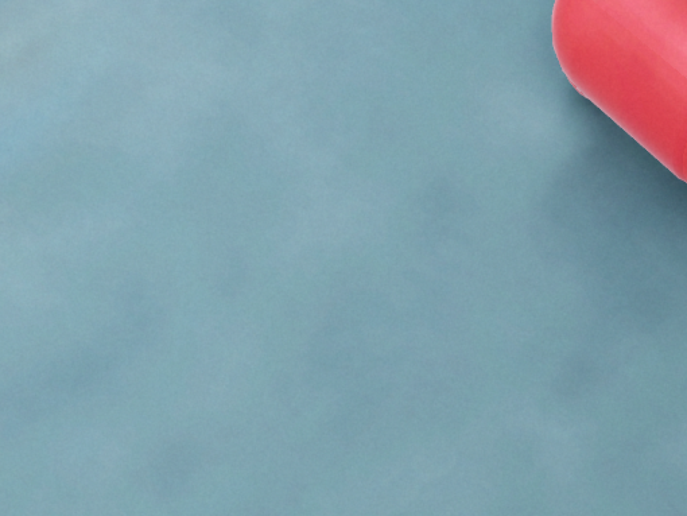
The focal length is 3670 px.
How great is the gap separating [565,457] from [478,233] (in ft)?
0.105

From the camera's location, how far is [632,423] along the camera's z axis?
1.356 ft

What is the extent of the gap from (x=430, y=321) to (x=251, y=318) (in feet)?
0.068

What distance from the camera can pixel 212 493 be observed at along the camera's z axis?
1.353 ft

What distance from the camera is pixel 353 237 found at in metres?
0.430

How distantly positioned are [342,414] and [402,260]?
0.071 feet

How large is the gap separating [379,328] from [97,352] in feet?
0.107

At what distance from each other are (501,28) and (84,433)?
7.4 cm

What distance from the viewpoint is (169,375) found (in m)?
0.421

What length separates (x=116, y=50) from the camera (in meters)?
0.448

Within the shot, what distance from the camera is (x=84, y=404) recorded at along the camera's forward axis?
0.420 meters

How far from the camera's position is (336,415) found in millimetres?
417

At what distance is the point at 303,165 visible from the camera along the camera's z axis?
1.431 ft

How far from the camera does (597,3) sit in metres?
0.402

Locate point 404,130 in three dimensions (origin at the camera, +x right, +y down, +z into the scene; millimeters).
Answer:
(7, -15, 438)

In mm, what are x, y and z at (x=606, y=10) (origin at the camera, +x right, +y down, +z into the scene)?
(29, -27, 401)

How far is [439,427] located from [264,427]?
0.020 meters

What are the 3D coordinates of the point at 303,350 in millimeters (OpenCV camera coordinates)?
(-5, 11, 422)
